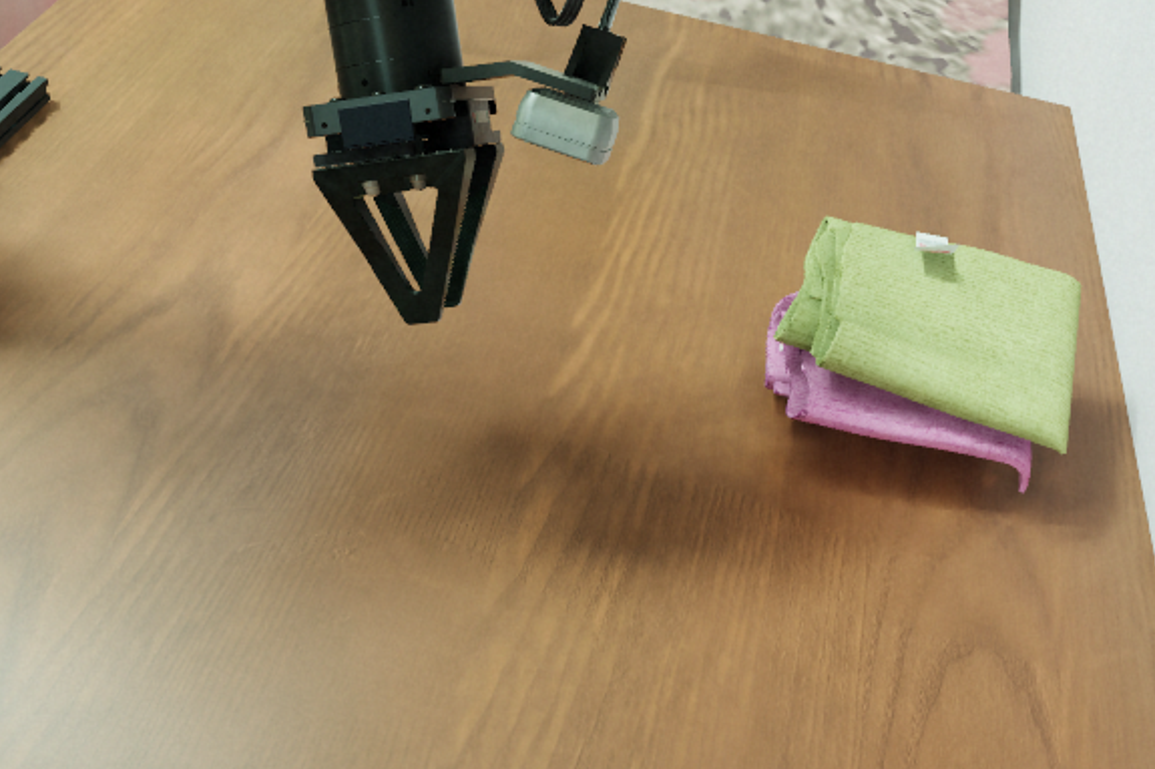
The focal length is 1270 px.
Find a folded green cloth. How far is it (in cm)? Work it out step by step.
Location: (981, 332)
Endpoints: (803, 273), (1074, 367)
Size in the image = sqrt((1074 - 803)**2 + (367 - 273)**2) = 287 px
Real size ~ 15.7 cm
Depth = focal length * real size / size in the image = 1270 * 15.7 / 287 = 69.5 cm
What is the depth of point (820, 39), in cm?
123.1
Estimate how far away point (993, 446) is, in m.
0.690
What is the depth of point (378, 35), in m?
0.545
